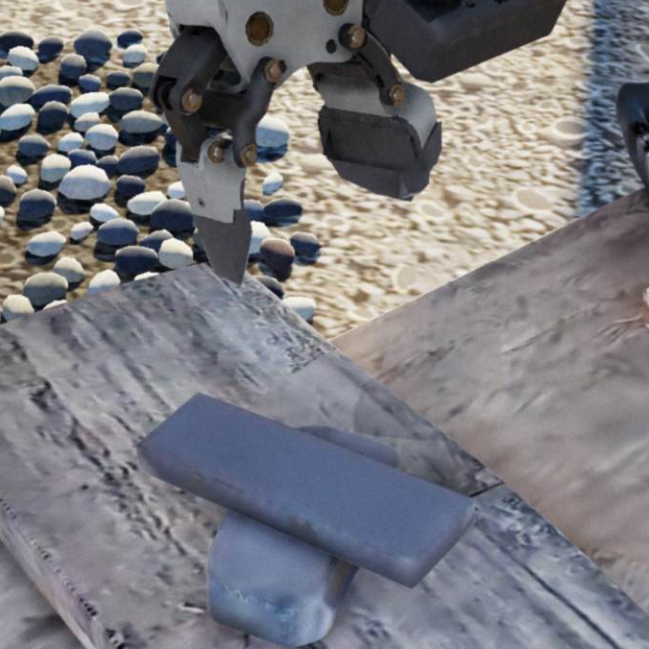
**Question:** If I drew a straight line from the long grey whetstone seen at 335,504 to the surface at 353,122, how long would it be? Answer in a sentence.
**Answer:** It comes to 16.3 cm.

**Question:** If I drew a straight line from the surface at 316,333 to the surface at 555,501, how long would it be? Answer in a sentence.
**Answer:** It comes to 15.7 cm.

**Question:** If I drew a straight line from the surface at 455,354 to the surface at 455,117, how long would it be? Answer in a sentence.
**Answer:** It comes to 167.4 cm.

